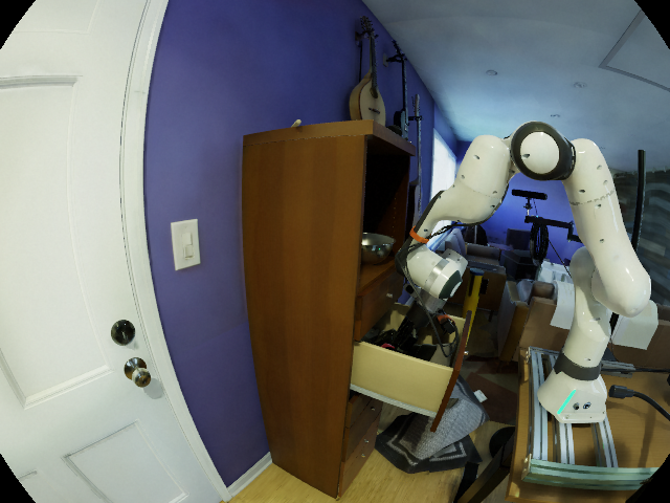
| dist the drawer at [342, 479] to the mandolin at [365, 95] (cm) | 171.8 |
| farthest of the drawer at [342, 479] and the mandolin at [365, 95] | mandolin |
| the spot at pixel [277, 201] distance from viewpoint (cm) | 67.7 |
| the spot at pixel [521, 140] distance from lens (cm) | 33.6 |
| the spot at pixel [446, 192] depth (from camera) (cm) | 53.9 |
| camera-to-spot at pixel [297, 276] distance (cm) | 69.1 |
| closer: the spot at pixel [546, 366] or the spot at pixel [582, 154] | spot at pixel [582, 154] |
